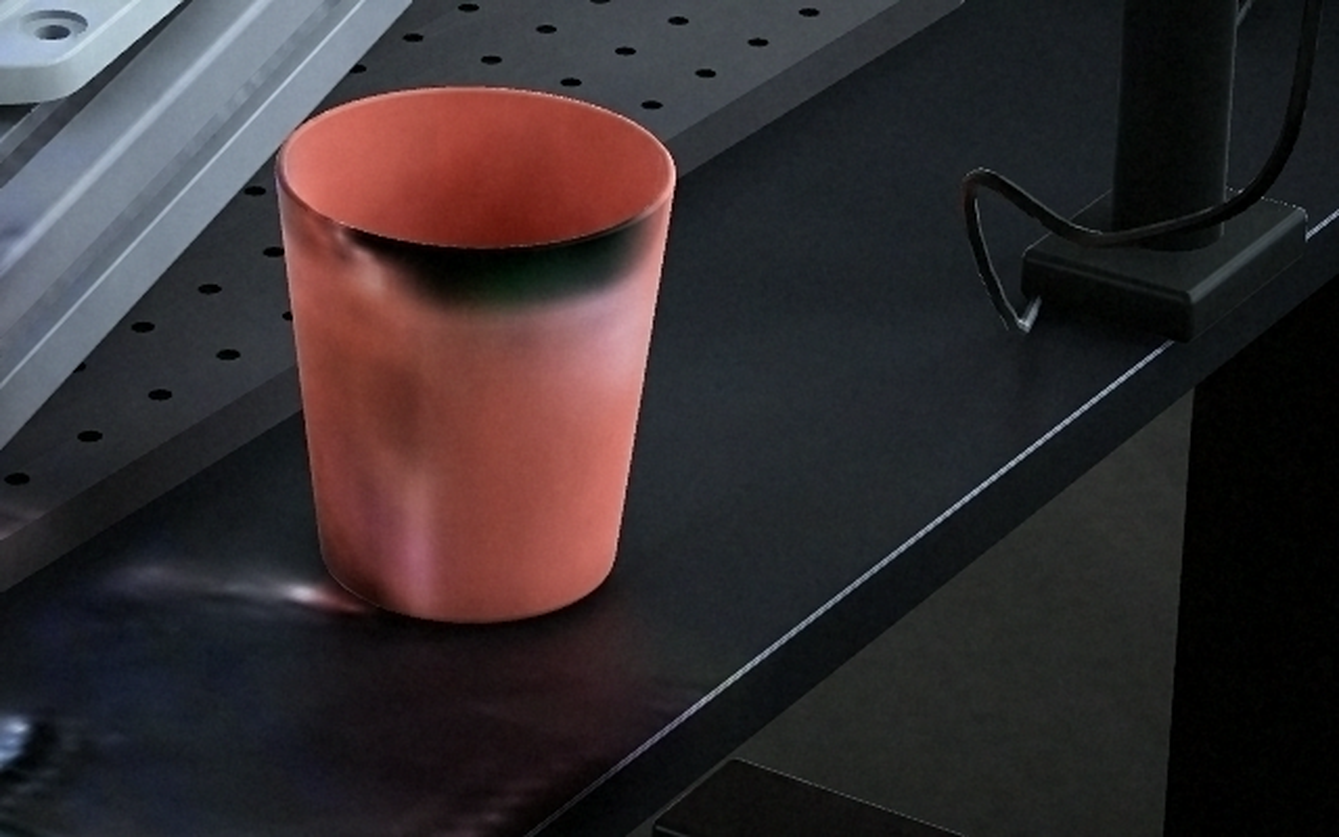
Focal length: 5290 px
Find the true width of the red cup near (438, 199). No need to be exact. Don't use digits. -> Seven centimetres
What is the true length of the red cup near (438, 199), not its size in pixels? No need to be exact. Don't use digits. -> Twelve centimetres
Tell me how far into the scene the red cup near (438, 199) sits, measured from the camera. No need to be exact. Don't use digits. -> One hundred seventeen centimetres
